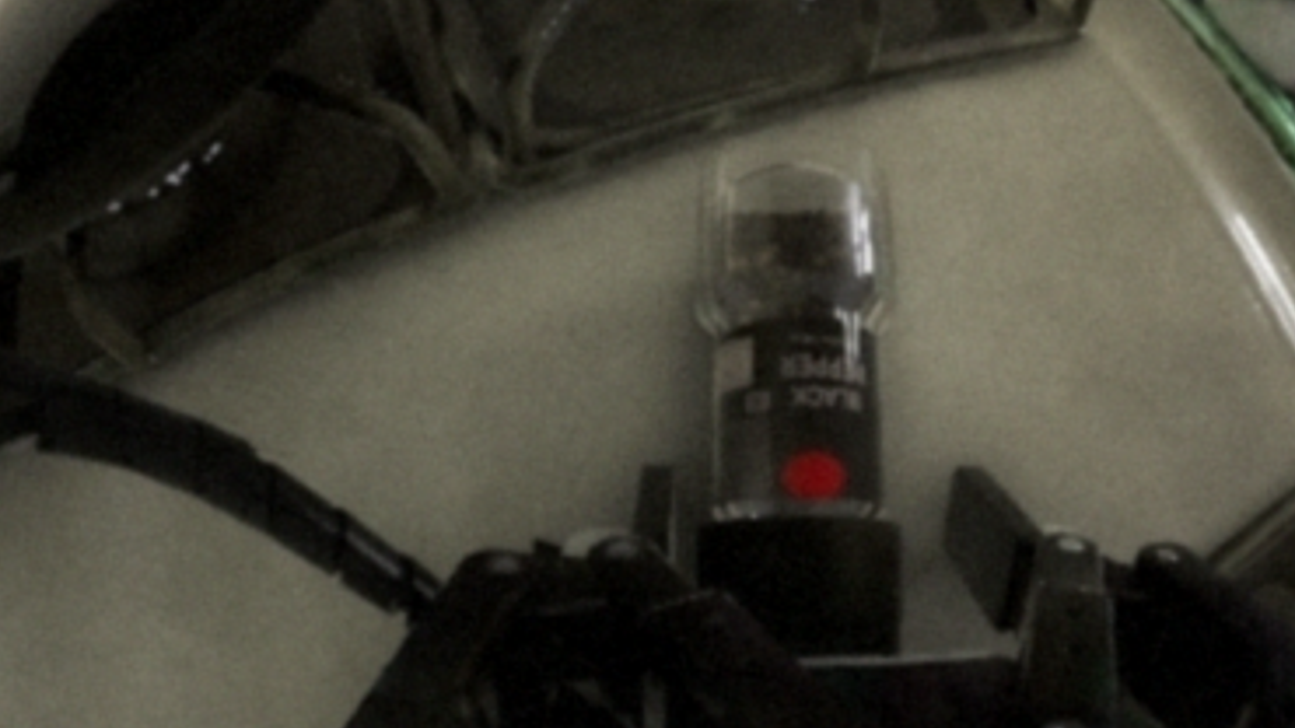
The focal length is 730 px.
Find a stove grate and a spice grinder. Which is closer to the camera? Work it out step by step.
Stove grate: at (673, 131), depth ≈ 18.9 cm
Spice grinder: at (782, 236), depth ≈ 13.9 cm
Compare the depths: 13.9 < 18.9
Answer: spice grinder
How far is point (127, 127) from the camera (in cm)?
10.1
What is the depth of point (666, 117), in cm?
19.4
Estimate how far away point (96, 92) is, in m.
0.09
